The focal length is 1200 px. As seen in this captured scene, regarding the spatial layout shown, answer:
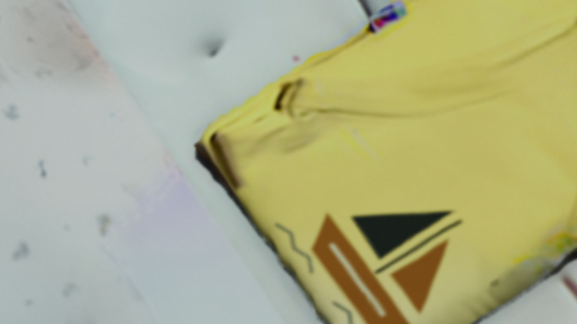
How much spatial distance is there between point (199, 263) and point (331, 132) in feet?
0.287

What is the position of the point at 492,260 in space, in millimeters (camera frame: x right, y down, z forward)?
(92, 44, 537)

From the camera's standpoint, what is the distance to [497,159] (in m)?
0.559

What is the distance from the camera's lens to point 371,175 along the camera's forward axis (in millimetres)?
563

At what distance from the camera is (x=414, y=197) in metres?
0.557

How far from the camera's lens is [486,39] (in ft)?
1.935

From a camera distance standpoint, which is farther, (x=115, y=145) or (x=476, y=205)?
(x=115, y=145)

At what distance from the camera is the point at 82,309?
558 millimetres

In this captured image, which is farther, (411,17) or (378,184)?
(411,17)

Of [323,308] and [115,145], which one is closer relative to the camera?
[323,308]

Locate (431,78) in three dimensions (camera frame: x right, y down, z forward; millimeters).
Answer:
(69, -40, 580)

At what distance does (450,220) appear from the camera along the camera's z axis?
0.549m

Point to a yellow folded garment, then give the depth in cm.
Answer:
(401, 184), 56.1 cm

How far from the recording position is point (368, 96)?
0.579 meters

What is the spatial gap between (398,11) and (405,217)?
0.112 m

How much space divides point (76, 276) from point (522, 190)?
8.29 inches

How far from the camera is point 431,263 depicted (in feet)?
1.776
